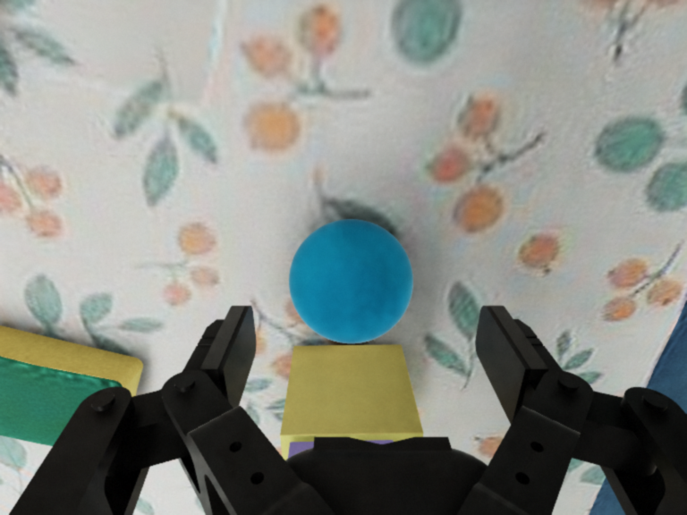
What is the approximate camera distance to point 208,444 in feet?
0.26

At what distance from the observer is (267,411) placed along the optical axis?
0.897ft

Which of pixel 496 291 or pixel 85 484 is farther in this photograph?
pixel 496 291

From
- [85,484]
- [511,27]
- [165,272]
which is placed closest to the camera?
[85,484]

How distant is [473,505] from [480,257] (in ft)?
0.58

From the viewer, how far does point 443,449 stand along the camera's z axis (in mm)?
87

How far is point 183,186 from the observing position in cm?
20.7

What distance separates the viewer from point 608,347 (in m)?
0.26

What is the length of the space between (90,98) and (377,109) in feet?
0.46

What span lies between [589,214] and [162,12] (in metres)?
0.24

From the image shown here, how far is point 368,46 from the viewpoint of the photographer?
0.18 m

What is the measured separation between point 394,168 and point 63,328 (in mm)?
227

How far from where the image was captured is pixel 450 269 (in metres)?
0.23

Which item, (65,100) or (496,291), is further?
(496,291)

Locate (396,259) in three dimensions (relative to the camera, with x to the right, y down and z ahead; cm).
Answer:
(2.4, 0.1, 17.7)

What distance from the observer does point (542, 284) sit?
23.5cm

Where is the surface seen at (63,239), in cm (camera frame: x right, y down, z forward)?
(-15.6, -1.0, 21.6)
